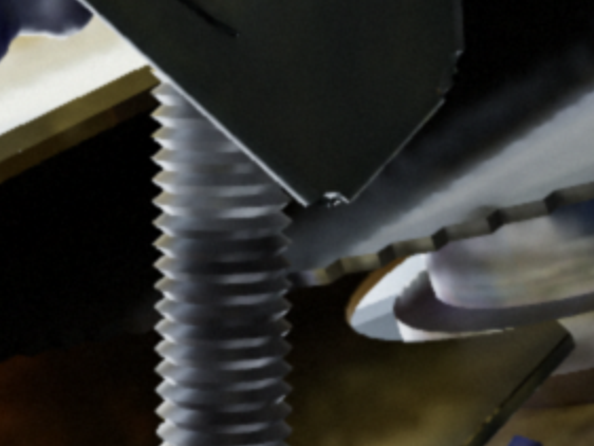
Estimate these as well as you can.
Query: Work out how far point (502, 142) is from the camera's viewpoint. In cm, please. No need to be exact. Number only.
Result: 34
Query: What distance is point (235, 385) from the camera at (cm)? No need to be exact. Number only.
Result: 13
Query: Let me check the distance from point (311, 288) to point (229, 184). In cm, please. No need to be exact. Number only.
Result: 42
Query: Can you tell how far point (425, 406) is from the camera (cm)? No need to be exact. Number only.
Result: 40
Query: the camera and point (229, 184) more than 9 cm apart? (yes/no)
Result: Yes
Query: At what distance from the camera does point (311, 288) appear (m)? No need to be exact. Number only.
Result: 0.55
